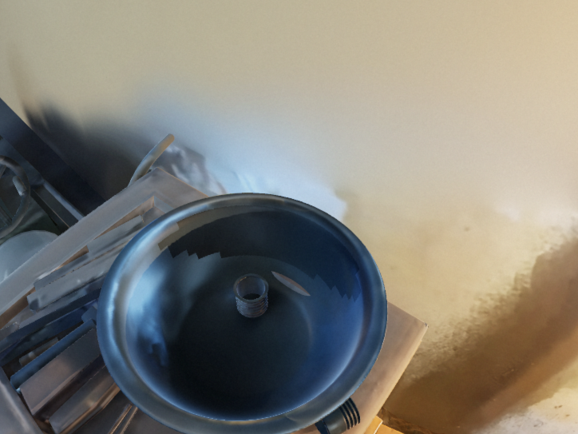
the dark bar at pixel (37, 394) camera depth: 0.217 m
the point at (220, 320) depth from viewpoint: 0.306 m
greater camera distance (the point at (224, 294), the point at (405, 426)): the point at (405, 426)
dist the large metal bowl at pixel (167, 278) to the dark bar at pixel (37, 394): 0.147 m
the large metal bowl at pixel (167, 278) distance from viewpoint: 0.307 m
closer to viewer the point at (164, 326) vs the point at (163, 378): the point at (163, 378)
